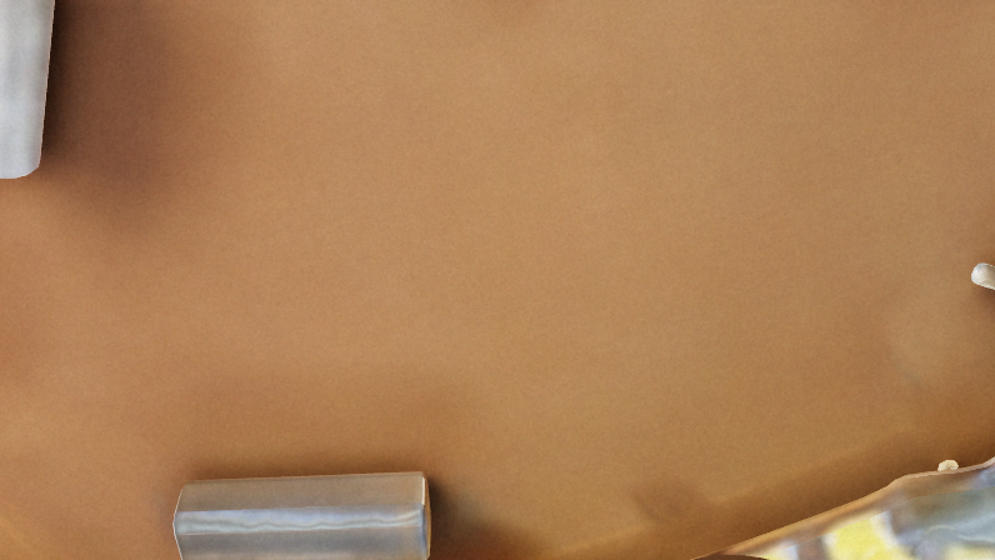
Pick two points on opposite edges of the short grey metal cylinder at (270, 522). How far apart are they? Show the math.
Real span ≈ 4.2 cm
Edges: (173, 526), (431, 517)
Apparent span = √((431 − 173)² + (526 − 517)²) = 258 px
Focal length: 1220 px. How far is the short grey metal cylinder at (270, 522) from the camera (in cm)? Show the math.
Distance from the camera = focal length × real span / apparent span = 1220 × 4.2 / 258 = 19.9 cm
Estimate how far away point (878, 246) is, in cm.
18.0
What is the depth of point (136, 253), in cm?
18.0
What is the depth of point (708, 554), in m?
0.21
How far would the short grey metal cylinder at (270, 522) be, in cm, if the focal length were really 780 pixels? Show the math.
Distance from the camera = focal length × real span / apparent span = 780 × 4.2 / 258 = 12.7 cm
